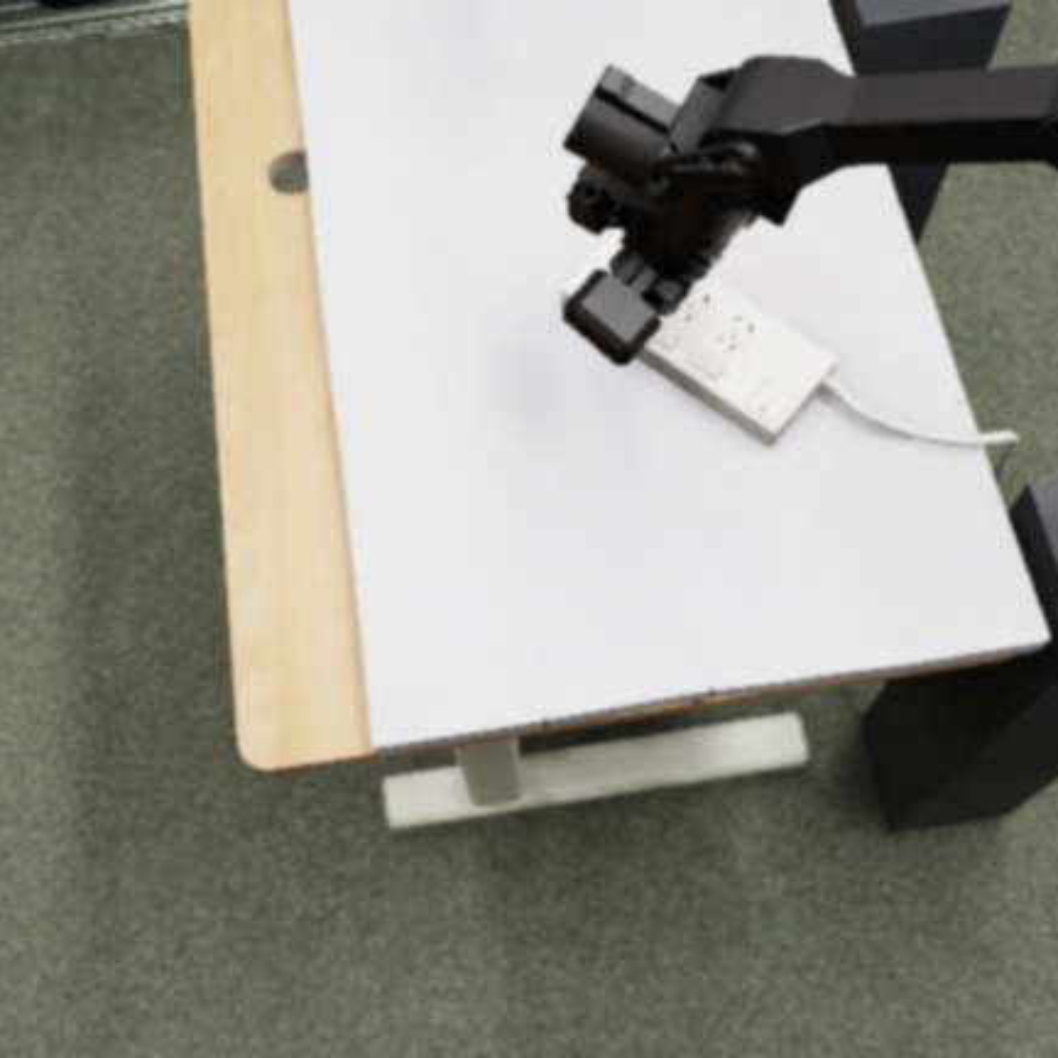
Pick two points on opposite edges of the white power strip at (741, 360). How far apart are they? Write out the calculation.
True size ~ 9.2 cm
Edges: (710, 408), (772, 315)
Size in pixels = sqrt((772 - 710)**2 + (408 - 315)**2) = 112 px
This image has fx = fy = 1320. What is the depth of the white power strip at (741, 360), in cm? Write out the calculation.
Depth = focal length * true size / size in pixels = 1320 * 9.2 / 112 = 108.4 cm
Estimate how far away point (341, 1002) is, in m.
1.519
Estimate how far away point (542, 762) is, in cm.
157.4
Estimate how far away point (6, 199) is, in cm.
203.6
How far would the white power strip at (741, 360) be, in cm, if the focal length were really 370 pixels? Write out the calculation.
Depth = focal length * true size / size in pixels = 370 * 9.2 / 112 = 30.4 cm
